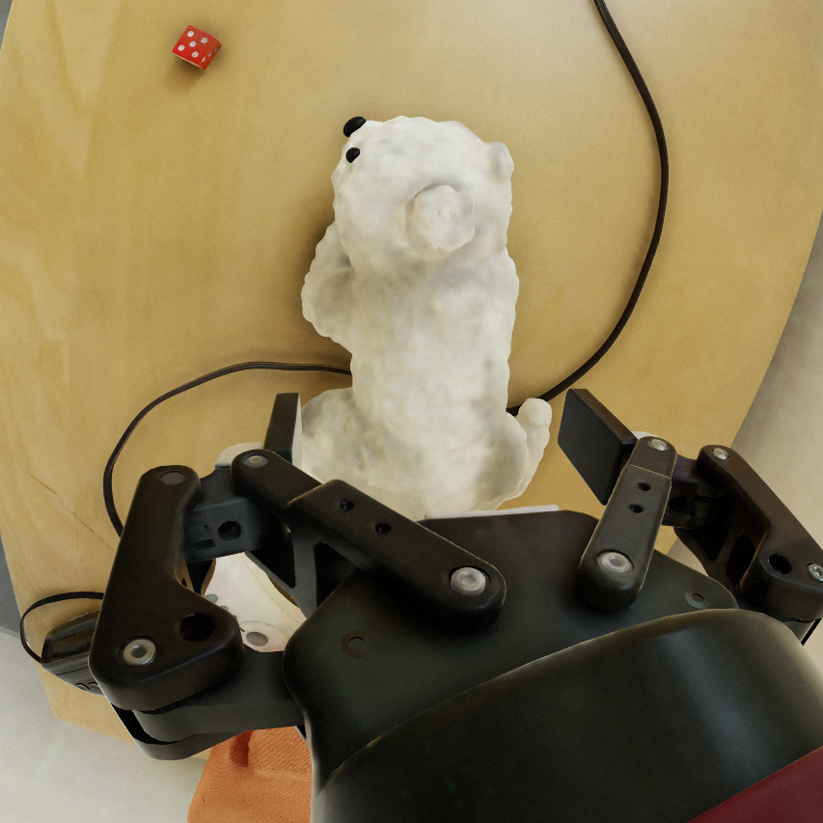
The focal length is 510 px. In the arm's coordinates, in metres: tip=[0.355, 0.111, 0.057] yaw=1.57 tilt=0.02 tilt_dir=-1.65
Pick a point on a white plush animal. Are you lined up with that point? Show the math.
White plush animal: pixel (387, 299)
Spot straight below the gripper: (408, 344)
Offset right in the image ≈ -0.015 m
Offset up in the image ≈ 0.032 m
Image right, in the arm's axes = (cos(yaw), sin(yaw)) = (cos(1.57), sin(1.57)) = (0.001, 1.000)
Image up, in the arm's axes = (-sin(yaw), cos(yaw)) = (-1.000, 0.001)
Move = offset right * image right + offset up * image up = -0.015 * (0.001, 1.000) + 0.032 * (-1.000, 0.001) = (-0.032, -0.015) m
Goal = tip + move = (0.355, 0.111) + (-0.032, -0.015) = (0.323, 0.096) m
Distance to move = sqrt((-0.032)^2 + (-0.015)^2) = 0.035 m
Lined up (within 0.02 m)? 0.035 >= 0.02, so no
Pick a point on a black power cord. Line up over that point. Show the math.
Black power cord: pixel (647, 97)
Spot straight below the gripper: (408, 344)
Offset right in the image ≈ 0.120 m
Offset up in the image ≈ 0.126 m
Image right, in the arm's axes = (cos(yaw), sin(yaw)) = (cos(1.57), sin(1.57)) = (0.001, 1.000)
Image up, in the arm's axes = (-sin(yaw), cos(yaw)) = (-1.000, 0.001)
Move = offset right * image right + offset up * image up = 0.120 * (0.001, 1.000) + 0.126 * (-1.000, 0.001) = (-0.126, 0.120) m
Goal = tip + move = (0.355, 0.111) + (-0.126, 0.120) = (0.229, 0.231) m
Distance to move = sqrt((-0.126)^2 + 0.120^2) = 0.174 m
Lined up before the move (within 0.02 m)? 0.174 >= 0.02, so no
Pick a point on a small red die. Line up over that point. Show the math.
Small red die: pixel (190, 45)
Spot straight below the gripper: (408, 344)
Offset right in the image ≈ -0.092 m
Offset up in the image ≈ 0.136 m
Image right, in the arm's axes = (cos(yaw), sin(yaw)) = (cos(1.57), sin(1.57)) = (0.001, 1.000)
Image up, in the arm's axes = (-sin(yaw), cos(yaw)) = (-1.000, 0.001)
Move = offset right * image right + offset up * image up = -0.092 * (0.001, 1.000) + 0.136 * (-1.000, 0.001) = (-0.136, -0.092) m
Goal = tip + move = (0.355, 0.111) + (-0.136, -0.092) = (0.219, 0.019) m
Distance to move = sqrt((-0.136)^2 + (-0.092)^2) = 0.164 m
Lined up before the move (within 0.02 m)? 0.164 >= 0.02, so no
